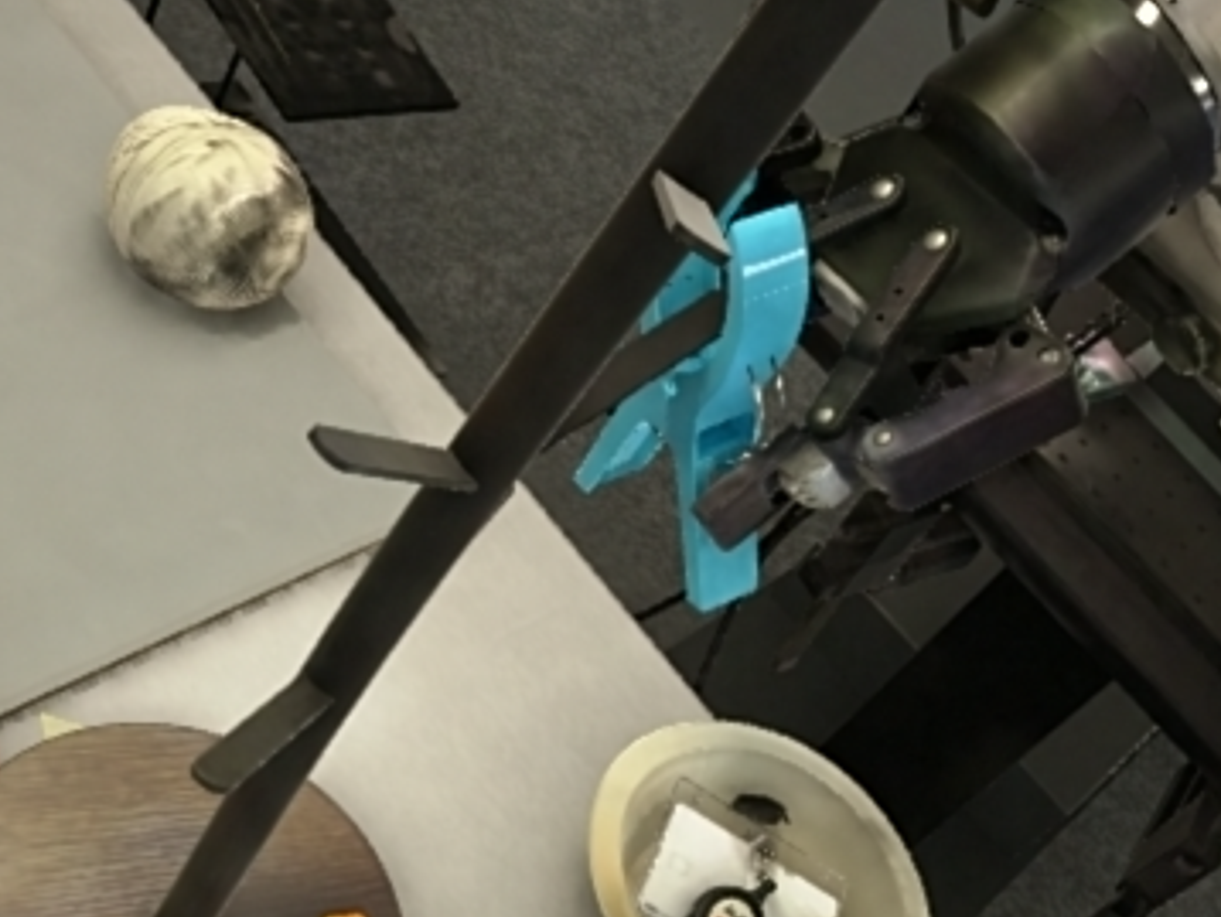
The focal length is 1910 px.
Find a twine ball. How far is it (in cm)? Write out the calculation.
Location: (226, 226)
Opposite edges: (106, 176), (310, 244)
Apparent span = √((310 − 106)² + (244 − 176)²) = 215 px
True span ≈ 8.9 cm
Depth = focal length × true span / apparent span = 1910 × 8.9 / 215 = 79.1 cm
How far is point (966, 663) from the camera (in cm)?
111.8
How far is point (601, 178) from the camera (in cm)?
232.2
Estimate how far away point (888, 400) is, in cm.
53.2
